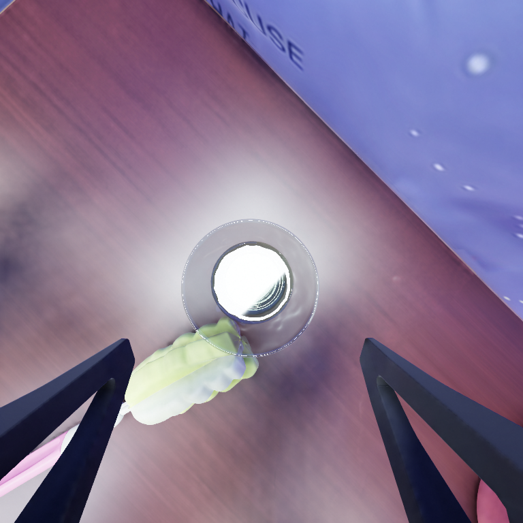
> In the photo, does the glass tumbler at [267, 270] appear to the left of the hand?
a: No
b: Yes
a
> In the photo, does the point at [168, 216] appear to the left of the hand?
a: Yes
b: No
a
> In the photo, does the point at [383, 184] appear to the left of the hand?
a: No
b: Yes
a
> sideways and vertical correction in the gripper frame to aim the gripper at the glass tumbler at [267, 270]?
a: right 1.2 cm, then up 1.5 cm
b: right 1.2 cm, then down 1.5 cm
b
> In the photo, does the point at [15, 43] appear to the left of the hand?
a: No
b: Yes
b
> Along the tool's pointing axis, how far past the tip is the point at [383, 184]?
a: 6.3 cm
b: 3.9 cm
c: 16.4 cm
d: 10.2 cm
c
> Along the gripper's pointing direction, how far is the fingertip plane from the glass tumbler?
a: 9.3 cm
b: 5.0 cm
a
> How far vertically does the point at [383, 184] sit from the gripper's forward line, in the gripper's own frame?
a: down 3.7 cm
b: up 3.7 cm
b
